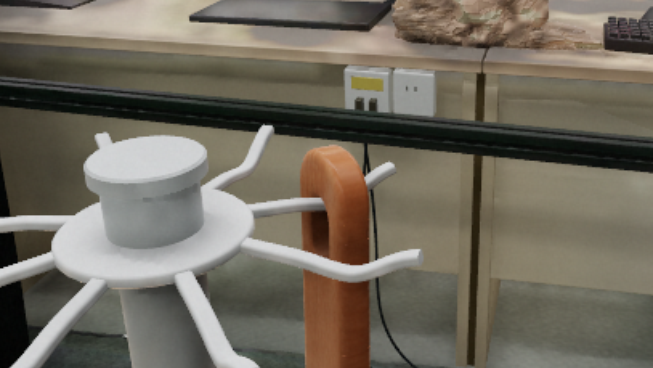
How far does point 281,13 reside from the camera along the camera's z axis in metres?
1.651

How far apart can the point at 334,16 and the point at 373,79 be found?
25.8 cm

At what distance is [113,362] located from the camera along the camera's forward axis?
178.3 cm

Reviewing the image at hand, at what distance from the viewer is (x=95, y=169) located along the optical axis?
0.525 feet

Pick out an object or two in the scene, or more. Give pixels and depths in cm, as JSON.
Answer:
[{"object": "white utensil rack stand", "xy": [158, 206], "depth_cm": 16.0}]

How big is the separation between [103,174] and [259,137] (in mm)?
66

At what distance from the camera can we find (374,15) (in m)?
1.612

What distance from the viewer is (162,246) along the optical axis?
16.4cm

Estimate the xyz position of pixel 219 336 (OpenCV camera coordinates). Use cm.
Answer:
(-1.9, 2.7, 14.1)

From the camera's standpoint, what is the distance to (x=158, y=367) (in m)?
0.177

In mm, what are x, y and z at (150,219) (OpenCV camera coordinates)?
(-35, 7, 160)

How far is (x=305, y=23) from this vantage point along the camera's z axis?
5.211 ft

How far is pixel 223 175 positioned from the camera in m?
0.200

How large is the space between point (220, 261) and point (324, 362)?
60 mm
